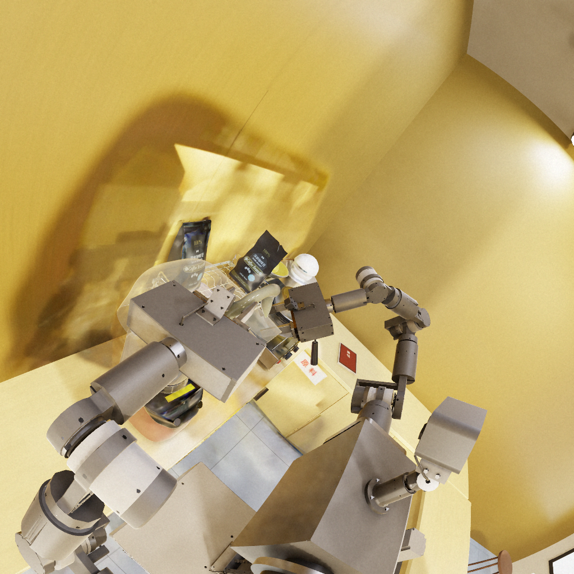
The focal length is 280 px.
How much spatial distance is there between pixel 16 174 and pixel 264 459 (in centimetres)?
183.9

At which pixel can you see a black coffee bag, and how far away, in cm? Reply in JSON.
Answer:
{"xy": [269, 257], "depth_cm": 100.2}

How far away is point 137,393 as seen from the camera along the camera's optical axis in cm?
20.9

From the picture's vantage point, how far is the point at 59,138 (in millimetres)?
295

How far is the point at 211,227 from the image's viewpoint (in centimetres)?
85.5

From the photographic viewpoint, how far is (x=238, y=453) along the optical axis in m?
1.492

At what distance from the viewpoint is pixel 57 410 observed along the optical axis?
1.795 ft

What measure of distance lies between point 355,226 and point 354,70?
1.150 metres

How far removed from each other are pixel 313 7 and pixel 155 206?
23.70 inches

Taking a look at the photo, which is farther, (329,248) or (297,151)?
(329,248)

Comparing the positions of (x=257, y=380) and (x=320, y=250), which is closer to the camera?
(x=257, y=380)

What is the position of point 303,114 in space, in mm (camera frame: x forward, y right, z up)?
(732, 50, 517)

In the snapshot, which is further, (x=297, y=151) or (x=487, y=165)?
(x=487, y=165)

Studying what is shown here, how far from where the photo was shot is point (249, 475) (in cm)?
141.5

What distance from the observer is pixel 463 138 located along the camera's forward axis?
1.333 meters

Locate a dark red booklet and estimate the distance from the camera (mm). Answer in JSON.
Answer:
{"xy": [348, 357], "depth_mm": 1656}

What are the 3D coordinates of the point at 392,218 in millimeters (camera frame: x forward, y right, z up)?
(1665, 669, 437)

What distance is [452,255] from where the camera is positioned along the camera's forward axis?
60.42 inches

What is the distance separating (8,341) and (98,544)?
52.0 cm
